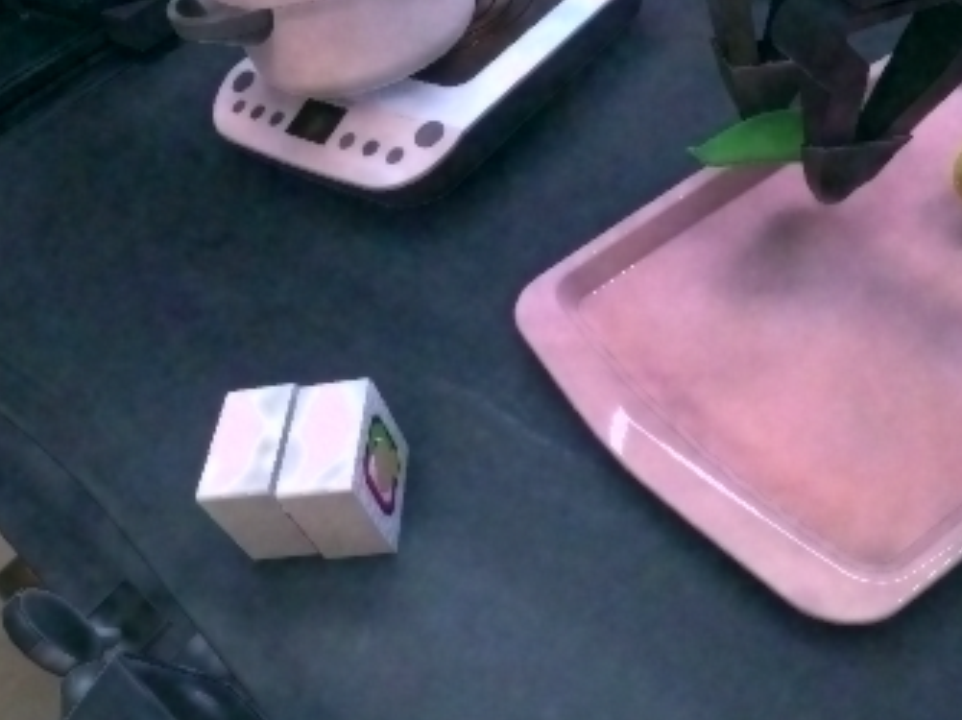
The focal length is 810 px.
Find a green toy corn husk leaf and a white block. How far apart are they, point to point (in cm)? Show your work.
Green toy corn husk leaf: at (761, 145), depth ≈ 24.5 cm
White block: at (246, 413), depth ≈ 23.1 cm
Difference across the image ≈ 17.2 cm
Depth difference = 24.5 - 23.1 = 1.4 cm
Total distance = √(difference across the image² + depth difference²) = √(17.2² + 1.4²) = 17.3 cm
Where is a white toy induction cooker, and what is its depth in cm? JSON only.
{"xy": [378, 159], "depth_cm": 32.5}
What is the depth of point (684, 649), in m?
0.197
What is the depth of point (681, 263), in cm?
28.1
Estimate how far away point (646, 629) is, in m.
0.202
